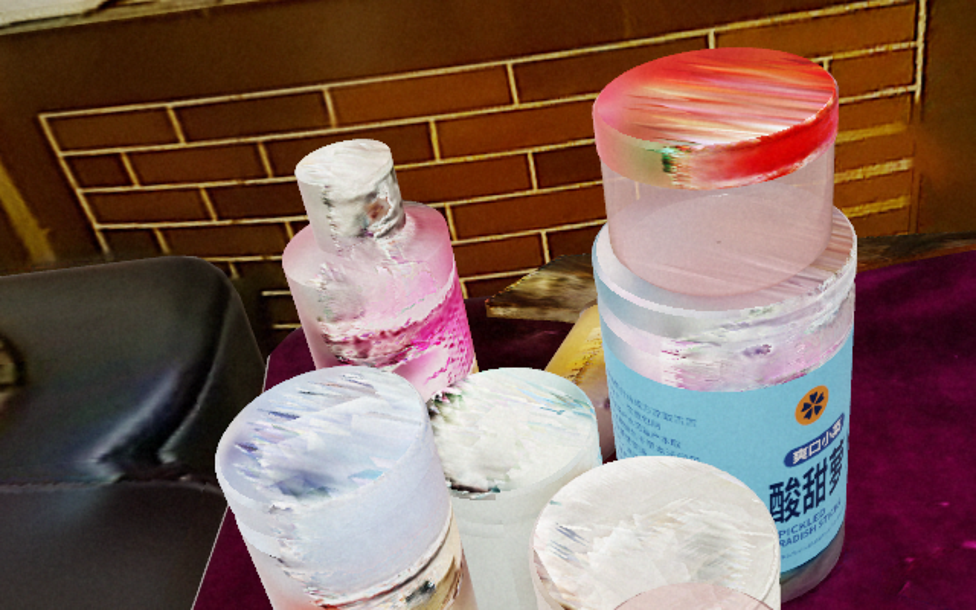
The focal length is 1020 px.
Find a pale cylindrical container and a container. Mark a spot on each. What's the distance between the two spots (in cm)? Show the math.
Pale cylindrical container: at (353, 476), depth ≈ 32.7 cm
Container: at (769, 231), depth ≈ 35.9 cm
Gap across the image ≈ 16.3 cm
Depth gap = 35.9 - 32.7 = 3.2 cm
Straight-line distance = √(gap across the image² + depth gap²) = √(16.3² + 3.2²) = 16.6 cm
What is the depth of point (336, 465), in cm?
33.3
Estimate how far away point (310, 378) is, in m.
0.374
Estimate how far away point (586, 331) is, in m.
0.557
